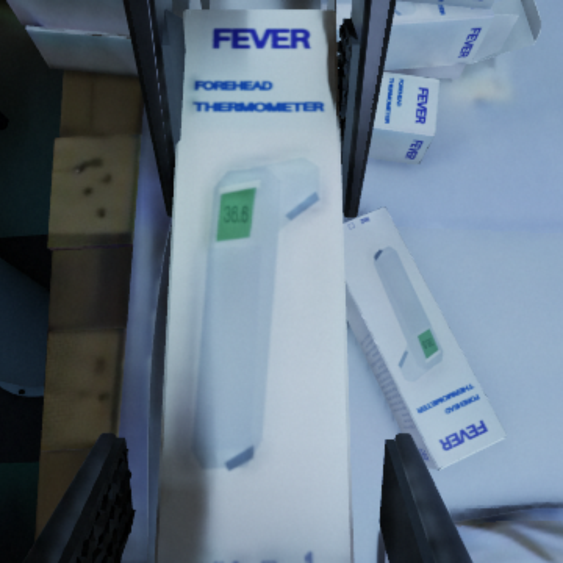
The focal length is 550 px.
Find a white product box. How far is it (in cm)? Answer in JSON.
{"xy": [413, 360], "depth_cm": 32.6}
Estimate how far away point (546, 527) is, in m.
0.322
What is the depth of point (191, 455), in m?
0.131
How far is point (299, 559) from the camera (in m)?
0.125
